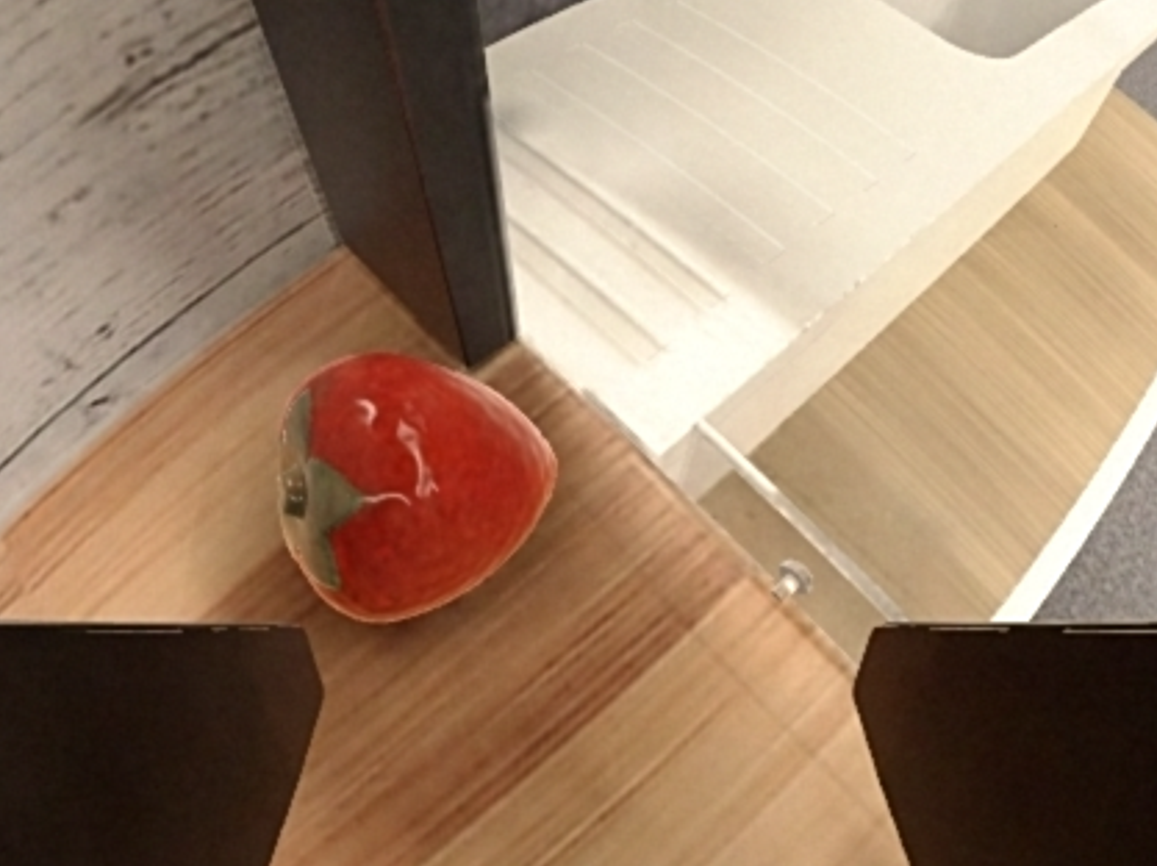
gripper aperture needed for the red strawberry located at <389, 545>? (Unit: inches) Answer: 1.6 in
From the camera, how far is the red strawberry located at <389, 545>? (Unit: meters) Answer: 0.100 m
